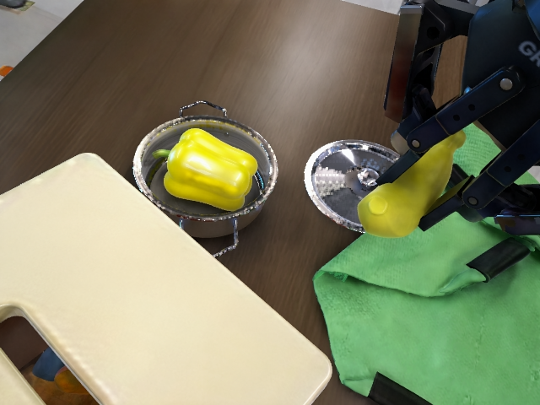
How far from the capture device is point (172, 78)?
44.9cm

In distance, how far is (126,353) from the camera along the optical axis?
0.175 m

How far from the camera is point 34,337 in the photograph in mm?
252

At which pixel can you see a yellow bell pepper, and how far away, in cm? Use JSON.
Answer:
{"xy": [206, 178], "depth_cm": 33.2}

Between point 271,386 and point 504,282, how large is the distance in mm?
237

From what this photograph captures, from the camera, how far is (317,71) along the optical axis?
0.484m

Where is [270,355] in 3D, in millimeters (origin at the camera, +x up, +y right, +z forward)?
(-56, 0, 182)

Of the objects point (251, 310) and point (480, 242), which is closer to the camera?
point (251, 310)

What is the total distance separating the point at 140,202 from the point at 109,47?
0.301 metres

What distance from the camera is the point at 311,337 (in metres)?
0.308

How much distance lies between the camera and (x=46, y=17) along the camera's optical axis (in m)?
1.683

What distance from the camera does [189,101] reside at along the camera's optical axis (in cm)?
43.2

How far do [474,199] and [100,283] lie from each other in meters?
0.176

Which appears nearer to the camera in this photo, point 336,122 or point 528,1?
point 528,1

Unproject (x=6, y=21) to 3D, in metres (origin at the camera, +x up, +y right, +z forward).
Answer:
(0.594, -0.866, 1.639)

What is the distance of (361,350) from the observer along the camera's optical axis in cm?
30.4

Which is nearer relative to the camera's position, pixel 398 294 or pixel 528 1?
pixel 528 1

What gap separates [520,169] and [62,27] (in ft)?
1.409
